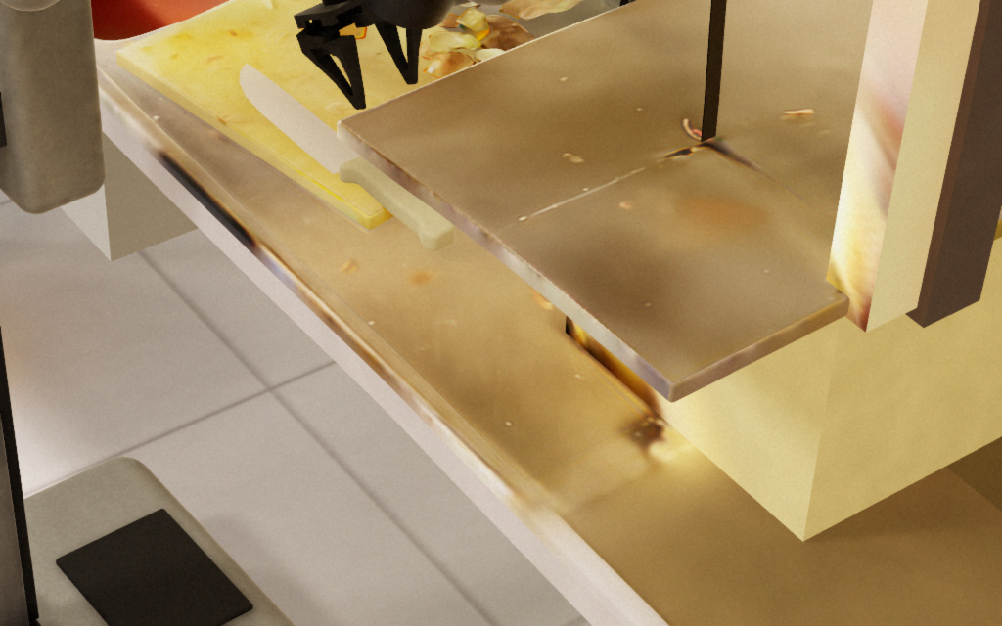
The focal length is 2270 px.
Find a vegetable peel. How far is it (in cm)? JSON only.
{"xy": [441, 38], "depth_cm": 237.4}
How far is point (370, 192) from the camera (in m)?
2.168
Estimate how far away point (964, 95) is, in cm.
152.6
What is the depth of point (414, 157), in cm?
174.8
